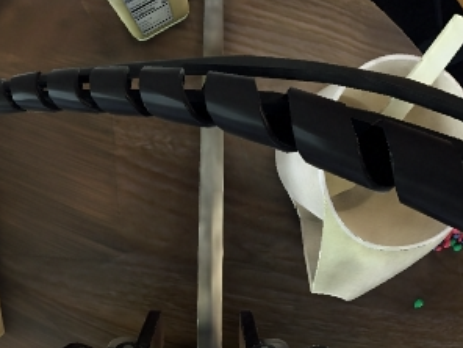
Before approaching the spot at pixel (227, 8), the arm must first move 1.6 centimetres right and 18.7 centimetres up.
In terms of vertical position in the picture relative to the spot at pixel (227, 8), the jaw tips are further down.
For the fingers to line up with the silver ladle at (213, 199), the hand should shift 0.6 centimetres right.
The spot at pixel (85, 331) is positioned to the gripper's left.
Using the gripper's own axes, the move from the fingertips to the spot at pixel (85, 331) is 8.9 centimetres left, 4.7 centimetres down and 5.7 centimetres forward.
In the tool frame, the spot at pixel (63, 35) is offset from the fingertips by 10.3 centimetres left, 17.2 centimetres up and 6.2 centimetres forward.
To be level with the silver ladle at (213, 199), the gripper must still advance 1.5 centimetres.
